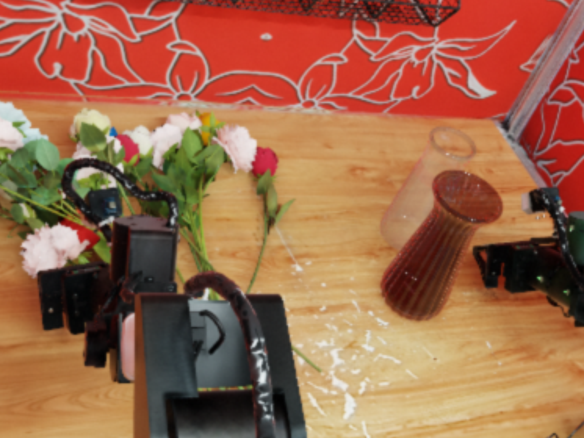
The range from the camera to the dark red rose seen at (x=265, y=180) is 120.4 centimetres.
A straight line from the dark red rose seen at (x=265, y=180) to the cream rose seen at (x=88, y=122) would be 28.0 centimetres long.
Measured in 3D, the distance from the surface at (x=519, y=282) to the brown ribbed glass vase seen at (x=443, y=249) is 13.9 centimetres.
From the lens, the brown ribbed glass vase seen at (x=443, y=249) is about 101.0 centimetres away.
Measured in 3D, the distance from the surface at (x=536, y=202) to the surface at (x=55, y=412) is 67.1 centimetres.
In this image, the depth of the surface at (x=313, y=172) is roughly 127.8 centimetres.
